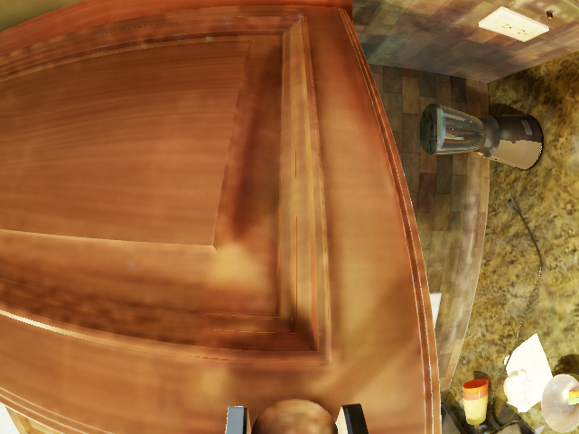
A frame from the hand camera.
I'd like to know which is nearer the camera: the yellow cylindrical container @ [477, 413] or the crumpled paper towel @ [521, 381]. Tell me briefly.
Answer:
The crumpled paper towel sits closer.
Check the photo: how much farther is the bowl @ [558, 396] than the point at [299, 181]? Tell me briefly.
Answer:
Something like 0.209 m.
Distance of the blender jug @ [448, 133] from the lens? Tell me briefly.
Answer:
Around 0.527 m.
